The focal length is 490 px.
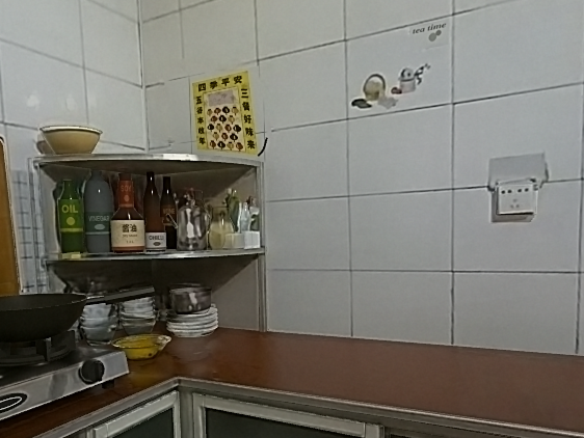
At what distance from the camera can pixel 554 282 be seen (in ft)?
4.69

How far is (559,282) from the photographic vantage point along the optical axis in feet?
4.68

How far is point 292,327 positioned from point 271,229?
0.37m

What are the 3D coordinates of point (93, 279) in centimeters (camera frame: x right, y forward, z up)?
(-74.7, 177.8, -23.4)

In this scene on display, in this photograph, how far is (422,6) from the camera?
1617 millimetres

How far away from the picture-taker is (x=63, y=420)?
0.98 metres

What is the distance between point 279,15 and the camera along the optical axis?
6.007 feet

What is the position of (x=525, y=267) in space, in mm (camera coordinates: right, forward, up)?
(673, 1464, -151)

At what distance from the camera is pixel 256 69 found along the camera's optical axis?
6.131 ft

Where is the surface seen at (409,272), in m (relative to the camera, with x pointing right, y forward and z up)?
(0.377, 1.607, -0.184)

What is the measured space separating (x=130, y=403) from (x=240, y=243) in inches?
29.97

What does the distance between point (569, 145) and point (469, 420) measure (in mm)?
860

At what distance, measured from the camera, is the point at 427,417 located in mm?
989

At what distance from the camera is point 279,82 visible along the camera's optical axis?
5.994 ft

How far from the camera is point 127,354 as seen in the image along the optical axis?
1421 mm

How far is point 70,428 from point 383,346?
3.191 ft

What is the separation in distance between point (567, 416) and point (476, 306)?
56.8 cm

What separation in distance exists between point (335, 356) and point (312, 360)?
8.1 cm
